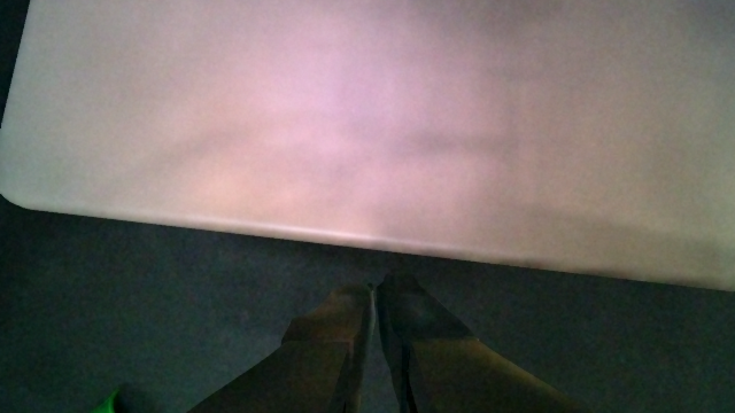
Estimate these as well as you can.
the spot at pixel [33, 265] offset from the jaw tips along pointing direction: 0.059 m
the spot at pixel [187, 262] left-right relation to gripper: left
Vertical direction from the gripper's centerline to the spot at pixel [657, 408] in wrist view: down
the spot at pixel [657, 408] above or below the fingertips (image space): below
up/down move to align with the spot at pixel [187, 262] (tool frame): down: 0.035 m
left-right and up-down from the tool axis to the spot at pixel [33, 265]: left: 0.151 m, down: 0.036 m
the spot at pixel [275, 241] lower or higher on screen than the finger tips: higher
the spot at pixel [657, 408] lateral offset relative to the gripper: right: 0.125 m
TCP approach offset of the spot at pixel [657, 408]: 0.027 m
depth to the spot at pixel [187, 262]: 0.167 m
